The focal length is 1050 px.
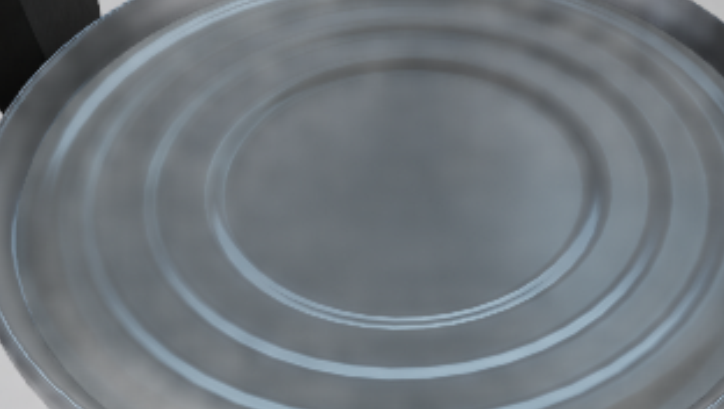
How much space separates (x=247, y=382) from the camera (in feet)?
0.302

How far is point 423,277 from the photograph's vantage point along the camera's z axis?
0.334ft

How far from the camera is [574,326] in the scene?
9.5cm

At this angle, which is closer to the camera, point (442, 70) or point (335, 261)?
point (335, 261)

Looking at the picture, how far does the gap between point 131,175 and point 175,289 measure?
0.69 inches

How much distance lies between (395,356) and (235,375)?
0.56 inches

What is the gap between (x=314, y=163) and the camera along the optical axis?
11.5 centimetres

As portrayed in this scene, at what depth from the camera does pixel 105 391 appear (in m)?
0.092

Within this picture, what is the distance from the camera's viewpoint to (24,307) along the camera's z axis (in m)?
0.099

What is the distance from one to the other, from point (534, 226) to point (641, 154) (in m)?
0.016

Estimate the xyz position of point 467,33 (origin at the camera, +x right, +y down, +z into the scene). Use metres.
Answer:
(0.013, -0.021, 0.129)

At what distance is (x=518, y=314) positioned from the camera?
97 millimetres

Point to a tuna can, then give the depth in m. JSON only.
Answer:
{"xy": [319, 212], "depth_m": 0.109}

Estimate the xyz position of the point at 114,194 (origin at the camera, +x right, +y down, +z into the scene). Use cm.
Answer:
(-2.5, -0.1, 11.1)

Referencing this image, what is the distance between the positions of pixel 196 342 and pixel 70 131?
0.034 m

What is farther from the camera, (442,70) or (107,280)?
(442,70)

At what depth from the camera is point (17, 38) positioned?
121 mm
